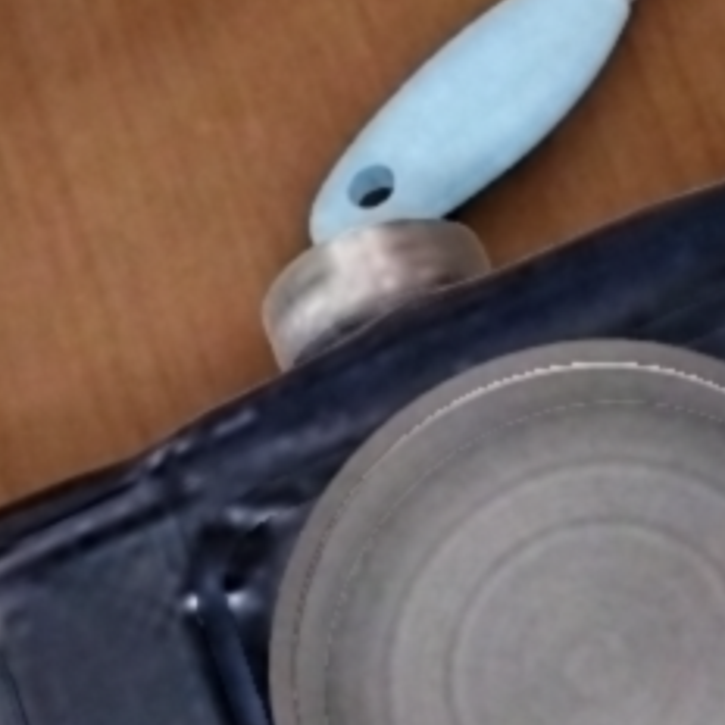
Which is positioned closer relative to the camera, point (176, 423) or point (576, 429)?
point (576, 429)

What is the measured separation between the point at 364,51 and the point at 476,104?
0.03 meters

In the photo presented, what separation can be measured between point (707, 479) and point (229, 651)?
0.08 metres

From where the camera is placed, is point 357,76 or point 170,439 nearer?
point 170,439

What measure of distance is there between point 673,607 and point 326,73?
0.16 m

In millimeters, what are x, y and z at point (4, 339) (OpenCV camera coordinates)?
(-49, -3, 495)

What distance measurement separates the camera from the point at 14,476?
0.49 meters

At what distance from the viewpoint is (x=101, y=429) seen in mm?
486

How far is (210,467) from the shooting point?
0.43 metres

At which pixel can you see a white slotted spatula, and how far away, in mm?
[514,64], 474 mm

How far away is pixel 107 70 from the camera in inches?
19.84

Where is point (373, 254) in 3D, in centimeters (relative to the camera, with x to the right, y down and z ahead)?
(0.1, -1.3, 44.1)

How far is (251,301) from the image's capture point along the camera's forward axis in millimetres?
486

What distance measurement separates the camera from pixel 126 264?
493mm

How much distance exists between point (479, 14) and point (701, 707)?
6.38 inches

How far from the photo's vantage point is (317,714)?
0.36 metres

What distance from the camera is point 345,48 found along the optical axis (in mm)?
494
